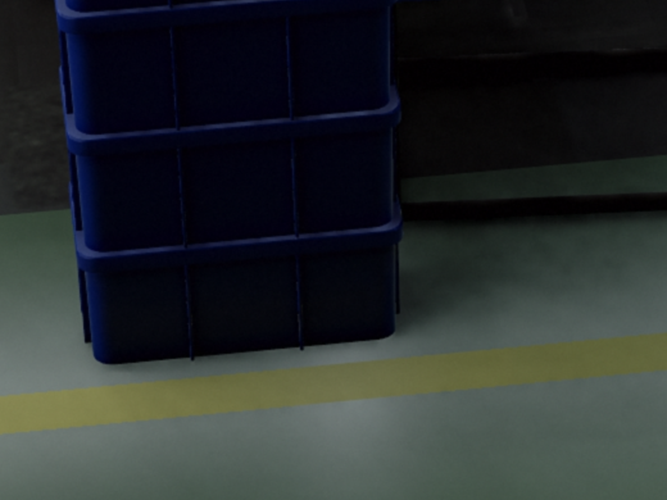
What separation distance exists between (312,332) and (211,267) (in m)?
0.15

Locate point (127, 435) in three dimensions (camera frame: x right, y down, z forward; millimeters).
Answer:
(-223, 201, 4348)

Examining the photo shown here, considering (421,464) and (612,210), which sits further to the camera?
(612,210)

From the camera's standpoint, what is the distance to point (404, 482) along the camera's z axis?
4.27 meters

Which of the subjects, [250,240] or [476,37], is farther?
[476,37]

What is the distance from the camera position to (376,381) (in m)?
4.41

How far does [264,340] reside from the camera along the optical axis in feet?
14.62

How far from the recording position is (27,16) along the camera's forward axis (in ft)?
16.56

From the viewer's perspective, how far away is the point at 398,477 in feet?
14.03

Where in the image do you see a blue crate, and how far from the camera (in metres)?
[155, 310], 4.414 metres

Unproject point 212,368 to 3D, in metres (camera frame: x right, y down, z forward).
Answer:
(-0.134, 0.131, 4.441)

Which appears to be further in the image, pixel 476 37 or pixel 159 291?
pixel 476 37

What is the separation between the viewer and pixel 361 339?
176.03 inches

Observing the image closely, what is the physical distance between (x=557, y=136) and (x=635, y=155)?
101mm

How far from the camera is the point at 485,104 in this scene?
15.929ft

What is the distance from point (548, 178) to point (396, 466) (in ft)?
1.85

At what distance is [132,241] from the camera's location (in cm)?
435.8

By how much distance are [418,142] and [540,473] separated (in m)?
0.65
